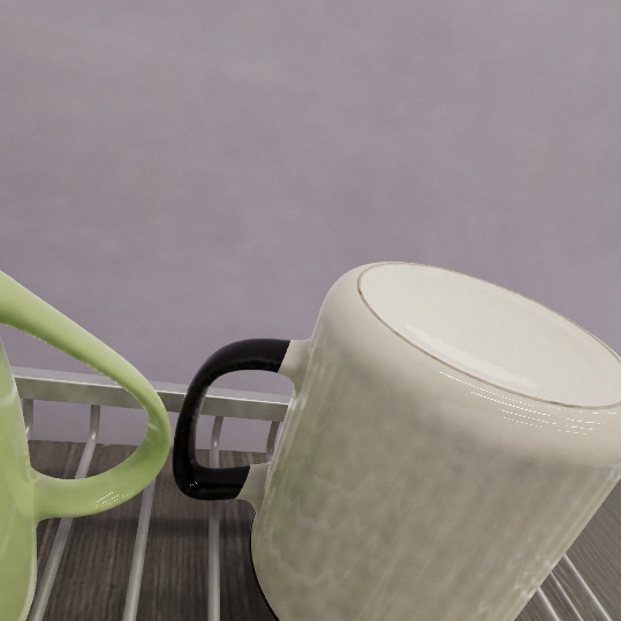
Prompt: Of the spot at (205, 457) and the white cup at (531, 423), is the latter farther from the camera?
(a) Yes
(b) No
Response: (b)

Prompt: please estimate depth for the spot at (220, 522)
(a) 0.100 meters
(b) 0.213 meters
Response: (b)

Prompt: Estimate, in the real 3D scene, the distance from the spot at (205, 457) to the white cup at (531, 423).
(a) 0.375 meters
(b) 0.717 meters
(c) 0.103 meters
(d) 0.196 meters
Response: (d)

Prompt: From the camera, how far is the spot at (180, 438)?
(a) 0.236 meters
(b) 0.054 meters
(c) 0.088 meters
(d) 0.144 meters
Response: (d)

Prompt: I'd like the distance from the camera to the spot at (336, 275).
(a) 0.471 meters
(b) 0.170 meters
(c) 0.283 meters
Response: (c)

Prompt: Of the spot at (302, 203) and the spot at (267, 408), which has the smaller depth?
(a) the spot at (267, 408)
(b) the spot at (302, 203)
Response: (a)

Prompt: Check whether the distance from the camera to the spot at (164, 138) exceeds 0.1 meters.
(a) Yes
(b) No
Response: (a)

